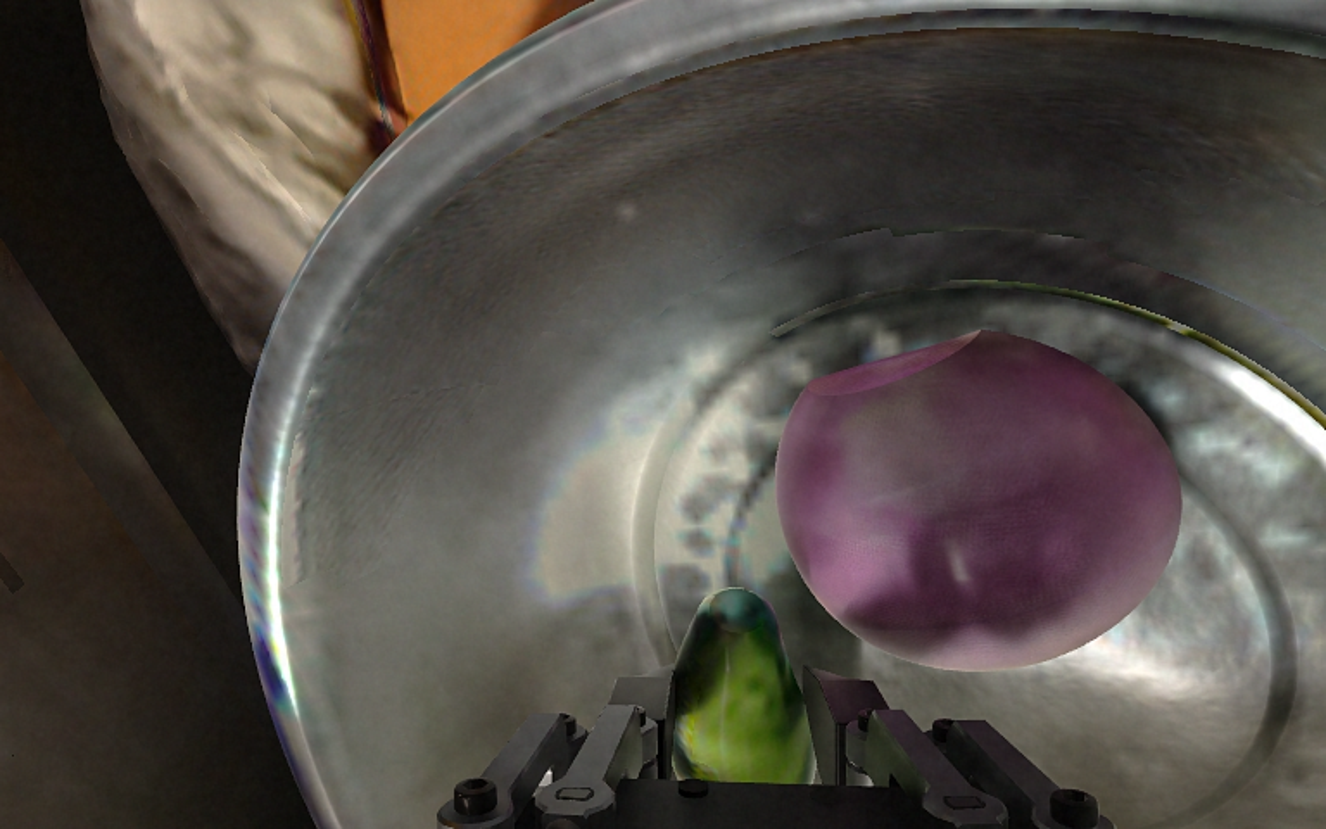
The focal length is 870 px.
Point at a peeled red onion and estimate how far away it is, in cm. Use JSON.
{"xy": [955, 515], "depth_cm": 18.0}
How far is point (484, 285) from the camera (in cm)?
18.4
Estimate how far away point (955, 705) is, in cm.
24.2
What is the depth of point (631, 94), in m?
0.12
